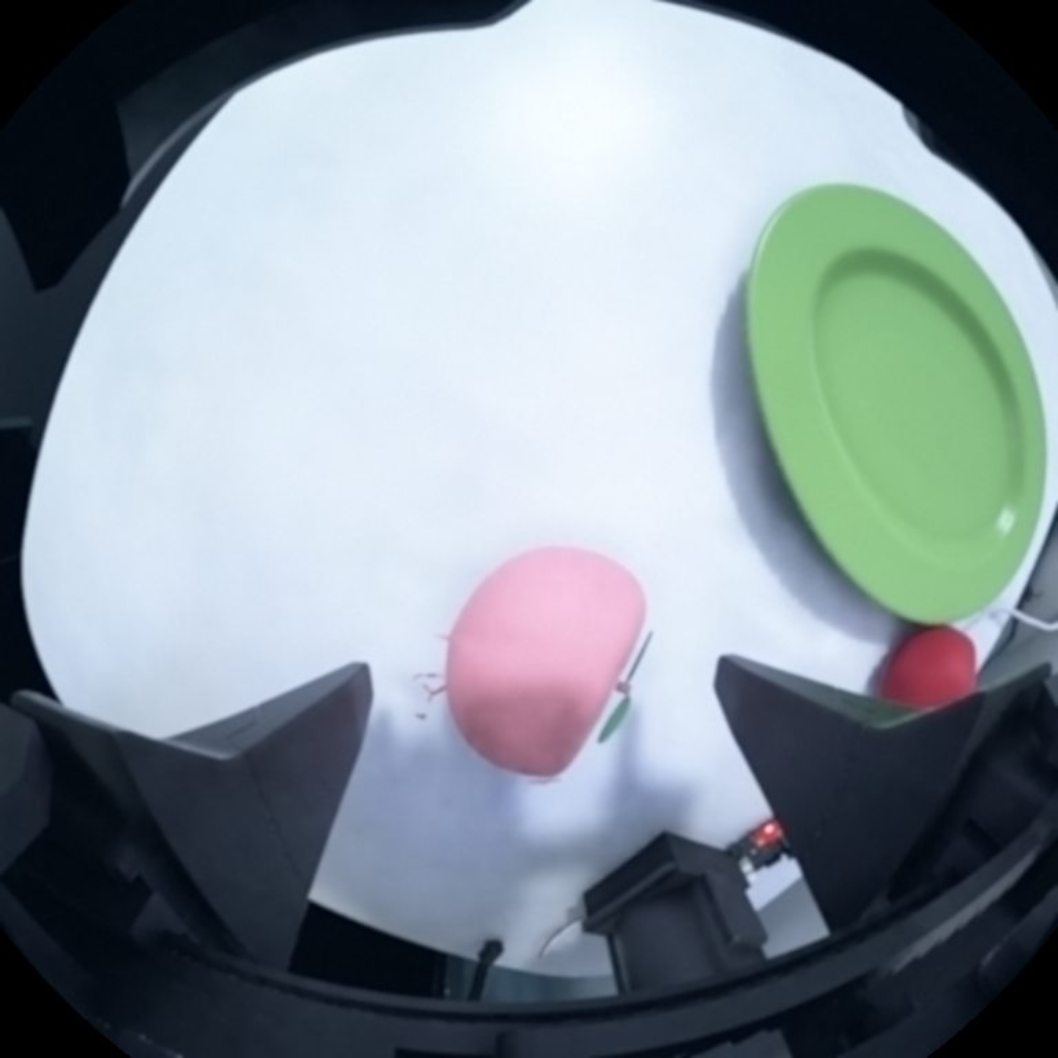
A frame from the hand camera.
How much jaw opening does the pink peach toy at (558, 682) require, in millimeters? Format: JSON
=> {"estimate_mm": 59}
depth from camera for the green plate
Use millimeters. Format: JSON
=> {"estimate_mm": 132}
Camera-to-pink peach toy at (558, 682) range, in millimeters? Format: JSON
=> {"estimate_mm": 92}
